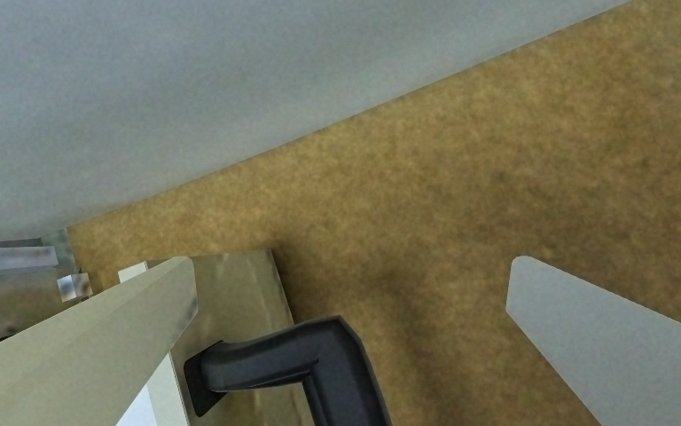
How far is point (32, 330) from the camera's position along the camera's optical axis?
0.048m

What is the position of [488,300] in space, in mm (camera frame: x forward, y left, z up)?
(302, -134, -79)

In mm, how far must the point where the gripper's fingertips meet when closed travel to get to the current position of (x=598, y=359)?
50

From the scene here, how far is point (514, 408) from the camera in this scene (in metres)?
0.293

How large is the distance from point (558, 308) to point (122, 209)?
0.404 meters

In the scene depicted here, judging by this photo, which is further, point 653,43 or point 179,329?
point 653,43

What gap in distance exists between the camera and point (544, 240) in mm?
299

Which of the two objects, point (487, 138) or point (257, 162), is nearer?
point (487, 138)

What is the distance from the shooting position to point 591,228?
295 mm

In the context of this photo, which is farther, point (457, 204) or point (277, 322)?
point (457, 204)

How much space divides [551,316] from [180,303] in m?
0.079

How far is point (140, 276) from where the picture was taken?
0.068 metres

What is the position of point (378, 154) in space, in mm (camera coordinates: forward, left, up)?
(325, -37, 57)

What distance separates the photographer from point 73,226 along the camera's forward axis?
36.4 cm

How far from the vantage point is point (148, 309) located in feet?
0.205

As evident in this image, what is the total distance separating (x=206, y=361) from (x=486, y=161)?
0.912 ft

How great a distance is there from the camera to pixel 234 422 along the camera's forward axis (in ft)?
0.598

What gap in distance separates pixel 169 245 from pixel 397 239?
236 mm

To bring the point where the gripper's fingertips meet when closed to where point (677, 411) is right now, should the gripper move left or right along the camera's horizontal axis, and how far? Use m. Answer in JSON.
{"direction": "right", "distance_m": 0.039}

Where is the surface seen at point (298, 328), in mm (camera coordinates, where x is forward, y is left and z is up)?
(169, 22, -59)

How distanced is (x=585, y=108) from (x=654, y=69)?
6.7 centimetres

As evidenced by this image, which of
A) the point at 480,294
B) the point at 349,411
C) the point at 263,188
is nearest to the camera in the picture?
the point at 349,411

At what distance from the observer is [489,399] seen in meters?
0.296

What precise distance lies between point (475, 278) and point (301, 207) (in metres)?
0.178

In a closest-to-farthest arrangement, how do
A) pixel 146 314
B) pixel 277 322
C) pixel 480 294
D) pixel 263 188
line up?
pixel 146 314 < pixel 277 322 < pixel 480 294 < pixel 263 188

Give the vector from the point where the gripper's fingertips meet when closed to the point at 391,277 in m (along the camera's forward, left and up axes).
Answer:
(0.231, -0.045, -0.043)

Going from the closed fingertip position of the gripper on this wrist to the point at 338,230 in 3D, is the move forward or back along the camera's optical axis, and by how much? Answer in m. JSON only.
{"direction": "forward", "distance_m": 0.241}
